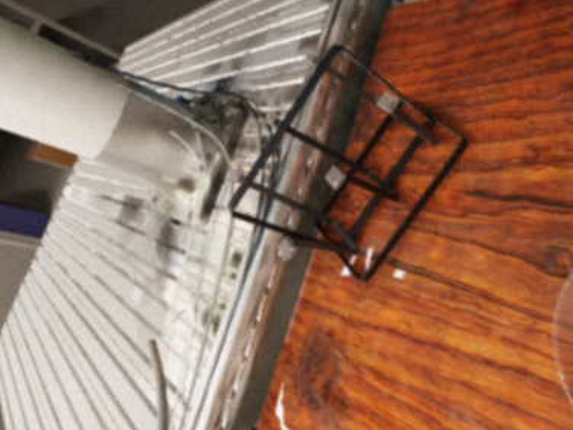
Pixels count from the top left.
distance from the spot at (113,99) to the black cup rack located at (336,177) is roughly 40 centimetres
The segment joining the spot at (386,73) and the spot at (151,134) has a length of 35 centimetres.
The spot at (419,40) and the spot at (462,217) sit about 26 centimetres from each other.
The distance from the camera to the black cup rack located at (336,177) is 36 centimetres.
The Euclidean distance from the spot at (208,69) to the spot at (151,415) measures 61 centimetres.
